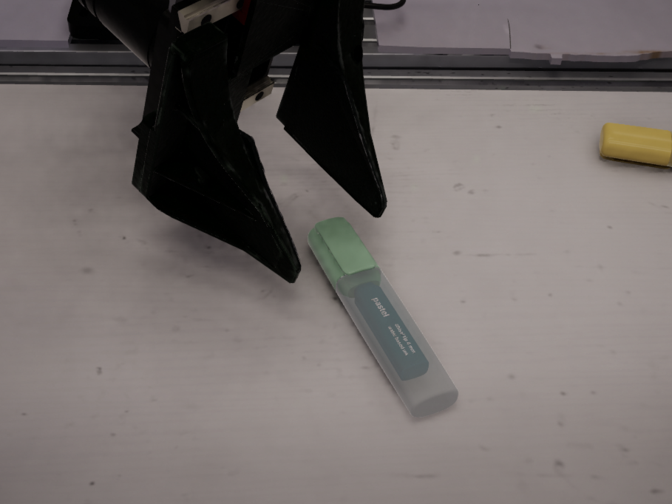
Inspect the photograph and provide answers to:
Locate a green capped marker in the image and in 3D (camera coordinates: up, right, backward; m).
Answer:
(395,343), at (-0.041, 0.027, -0.409)

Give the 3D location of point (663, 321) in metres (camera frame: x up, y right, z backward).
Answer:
(-0.034, 0.162, -0.450)

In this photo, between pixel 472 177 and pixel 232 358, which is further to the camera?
pixel 472 177

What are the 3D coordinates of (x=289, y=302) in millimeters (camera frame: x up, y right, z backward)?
(-25, -23, -448)

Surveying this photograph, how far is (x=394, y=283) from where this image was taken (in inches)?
18.14

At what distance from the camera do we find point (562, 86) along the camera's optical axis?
2.055 feet

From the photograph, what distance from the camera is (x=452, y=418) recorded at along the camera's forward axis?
401mm

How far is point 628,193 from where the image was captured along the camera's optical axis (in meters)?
0.523

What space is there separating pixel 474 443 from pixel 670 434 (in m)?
0.088

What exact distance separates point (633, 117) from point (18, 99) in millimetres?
385

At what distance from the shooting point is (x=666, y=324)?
449 mm

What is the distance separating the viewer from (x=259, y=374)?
1.359ft

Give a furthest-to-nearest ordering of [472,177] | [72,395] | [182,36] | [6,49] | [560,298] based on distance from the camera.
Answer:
[6,49], [472,177], [560,298], [72,395], [182,36]

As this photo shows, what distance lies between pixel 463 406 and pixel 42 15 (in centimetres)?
41.3

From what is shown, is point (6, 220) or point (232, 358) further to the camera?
point (6, 220)

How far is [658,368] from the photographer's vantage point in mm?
428

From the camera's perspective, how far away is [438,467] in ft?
1.255

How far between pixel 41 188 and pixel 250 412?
0.192 meters
